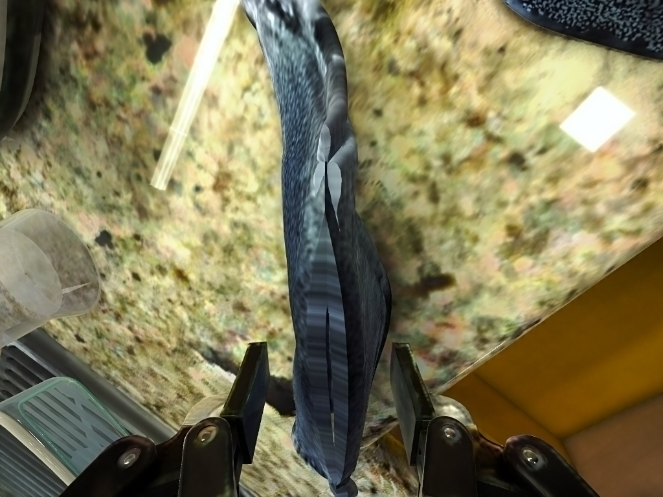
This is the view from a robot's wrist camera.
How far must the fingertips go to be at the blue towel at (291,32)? 5.1 in from the fingertips.
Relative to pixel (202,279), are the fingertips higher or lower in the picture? In the picture, the fingertips appear lower than pixel (202,279).
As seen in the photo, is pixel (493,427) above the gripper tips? No.
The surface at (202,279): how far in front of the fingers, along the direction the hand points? 2.9 in ahead.
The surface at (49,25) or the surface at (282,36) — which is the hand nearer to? The nearer one: the surface at (282,36).
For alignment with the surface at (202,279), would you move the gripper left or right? Left, I think.
